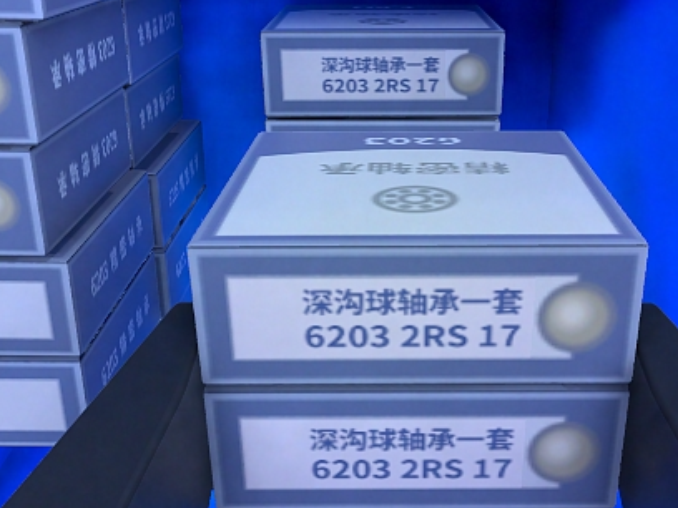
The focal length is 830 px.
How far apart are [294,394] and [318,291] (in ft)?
0.040

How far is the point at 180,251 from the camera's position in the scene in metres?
0.184

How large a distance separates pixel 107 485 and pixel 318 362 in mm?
24

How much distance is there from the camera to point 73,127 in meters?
0.133

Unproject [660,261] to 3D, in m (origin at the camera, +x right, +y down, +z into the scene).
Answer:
(0.053, 0.001, 0.135)

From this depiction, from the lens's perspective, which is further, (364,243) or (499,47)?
(499,47)

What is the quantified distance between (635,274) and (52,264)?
0.082 metres

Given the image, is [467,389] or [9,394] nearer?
[467,389]

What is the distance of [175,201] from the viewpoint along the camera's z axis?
180 millimetres

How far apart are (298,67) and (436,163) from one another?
5.9 cm

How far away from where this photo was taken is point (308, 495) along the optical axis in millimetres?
92

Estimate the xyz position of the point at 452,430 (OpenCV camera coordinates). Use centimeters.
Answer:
(1.2, 1.9, 8.8)

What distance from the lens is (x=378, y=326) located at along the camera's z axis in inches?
3.29

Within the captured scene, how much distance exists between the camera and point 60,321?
0.126 metres

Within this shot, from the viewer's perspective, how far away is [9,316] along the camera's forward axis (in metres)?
0.126

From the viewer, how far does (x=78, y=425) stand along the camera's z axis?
0.078 metres

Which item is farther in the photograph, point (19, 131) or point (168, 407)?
point (19, 131)
